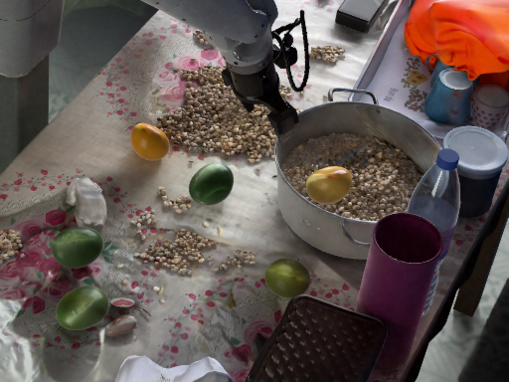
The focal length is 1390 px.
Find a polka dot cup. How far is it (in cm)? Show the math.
Pixel: (489, 100)
Endpoints: (490, 84), (490, 128)
Size in the image = 128 - 84 = 44 px
Physical size: about 7.8 cm
Distance from the camera = focal length * physical size / size in the image = 1390 * 7.8 / 44 = 246.4 cm
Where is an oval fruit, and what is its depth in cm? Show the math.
Pixel: (140, 139)
Endpoints: (131, 133), (167, 151)
Size in the image = sqrt((167 - 131)^2 + (151 - 133)^2) = 40 px
Physical size: about 6.9 cm
Distance from the camera = focal length * physical size / size in the image = 1390 * 6.9 / 40 = 239.8 cm
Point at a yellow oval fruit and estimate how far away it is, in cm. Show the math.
Pixel: (332, 181)
Endpoints: (306, 185), (351, 185)
Size in the image = 351 - 306 = 45 px
Physical size: about 7.3 cm
Distance from the camera = focal length * physical size / size in the image = 1390 * 7.3 / 45 = 225.5 cm
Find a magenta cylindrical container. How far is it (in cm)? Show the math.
Pixel: (392, 254)
Endpoints: (360, 284), (426, 299)
Size in the image = sqrt((426 - 360)^2 + (299 - 284)^2) = 68 px
Physical size: about 9.7 cm
Distance from the camera = focal length * physical size / size in the image = 1390 * 9.7 / 68 = 198.3 cm
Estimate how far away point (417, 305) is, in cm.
200.5
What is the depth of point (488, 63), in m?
2.49
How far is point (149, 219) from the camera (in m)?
2.27
